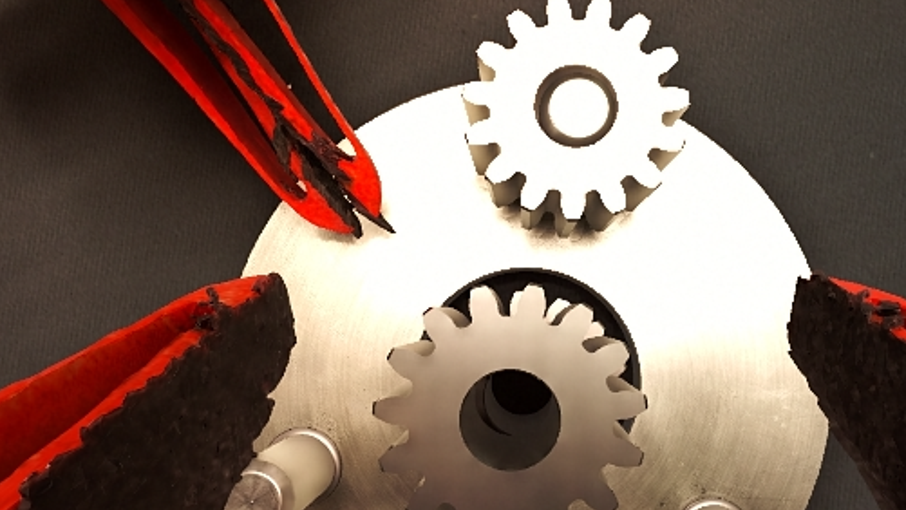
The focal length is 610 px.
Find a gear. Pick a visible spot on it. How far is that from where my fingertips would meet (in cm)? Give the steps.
Where the fingertips would meet: at (537, 339), depth ≈ 8.3 cm
Gear: at (583, 425), depth ≈ 9.3 cm
Ahead = object depth - fingertip depth = 9.3 - 8.3 = 1.0 cm
Right of the fingertips ≈ 0.7 cm
Down from the fingertips ≈ 1.4 cm
Total distance = √(ahead² + right² + down²) = √(1.0² + 0.7² + 1.4²) = 1.9 cm
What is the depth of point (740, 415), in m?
0.136
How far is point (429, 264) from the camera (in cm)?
13.7
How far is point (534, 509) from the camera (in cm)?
9.3
